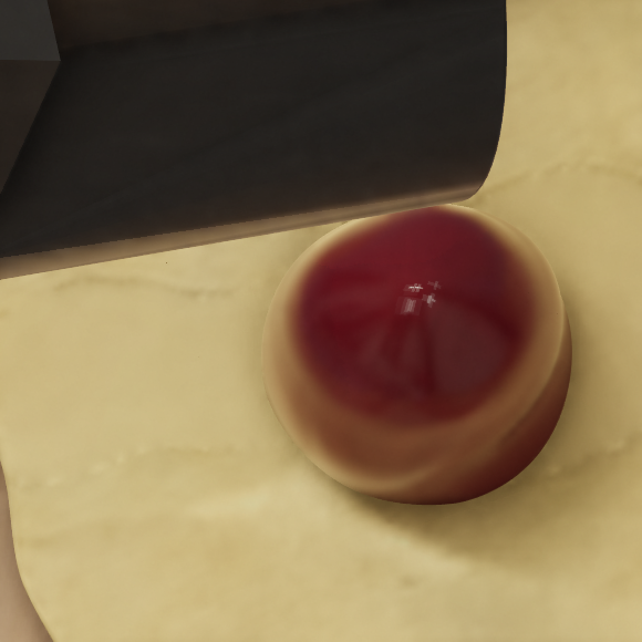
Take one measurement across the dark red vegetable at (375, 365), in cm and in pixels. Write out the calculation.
Actual size: about 4.1 cm
Endpoints: (263, 384), (570, 333)
Size in pixels = sqrt((570 - 263)^2 + (384 - 333)^2) = 311 px
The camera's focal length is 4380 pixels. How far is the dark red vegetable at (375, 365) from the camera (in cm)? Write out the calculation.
Depth = focal length * actual size / size in pixels = 4380 * 4.1 / 311 = 57.7 cm
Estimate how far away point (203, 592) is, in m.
0.59
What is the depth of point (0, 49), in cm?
35.3
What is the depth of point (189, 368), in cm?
59.6
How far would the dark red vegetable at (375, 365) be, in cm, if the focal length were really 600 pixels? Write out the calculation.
Depth = focal length * actual size / size in pixels = 600 * 4.1 / 311 = 7.9 cm
